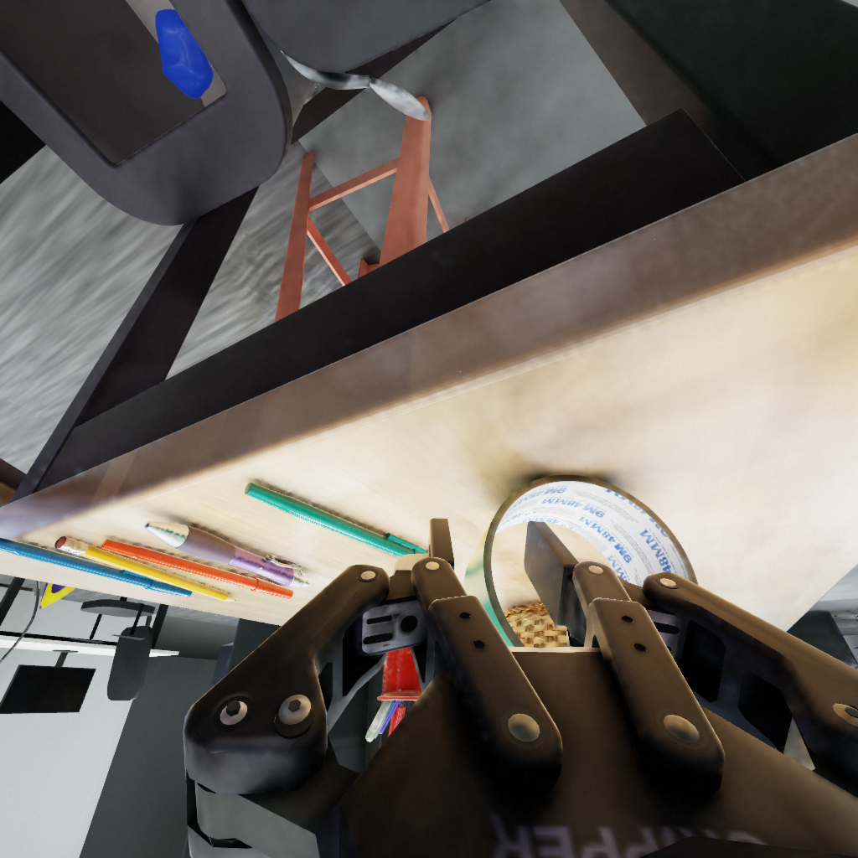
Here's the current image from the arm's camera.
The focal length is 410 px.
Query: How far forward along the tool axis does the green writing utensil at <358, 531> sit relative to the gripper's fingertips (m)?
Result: Approx. 0.055 m.
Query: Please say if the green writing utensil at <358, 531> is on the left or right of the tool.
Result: Left, no doubt.
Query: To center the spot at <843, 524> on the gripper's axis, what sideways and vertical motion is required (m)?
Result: Move the gripper 0.204 m right and 0.017 m down.
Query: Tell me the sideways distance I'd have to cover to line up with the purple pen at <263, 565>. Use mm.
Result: 131 mm left, more or less.
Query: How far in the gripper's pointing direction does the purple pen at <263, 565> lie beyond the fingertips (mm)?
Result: About 100 mm, forward only.
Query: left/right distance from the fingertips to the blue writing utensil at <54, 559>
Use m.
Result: That's 0.272 m left.
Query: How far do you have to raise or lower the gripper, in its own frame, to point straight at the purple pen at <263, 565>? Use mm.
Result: Shift 65 mm down.
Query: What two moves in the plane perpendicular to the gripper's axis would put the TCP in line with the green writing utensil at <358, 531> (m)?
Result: You'd move 0.060 m left and 0.021 m down.
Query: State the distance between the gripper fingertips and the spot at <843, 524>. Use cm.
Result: 21.0 cm.
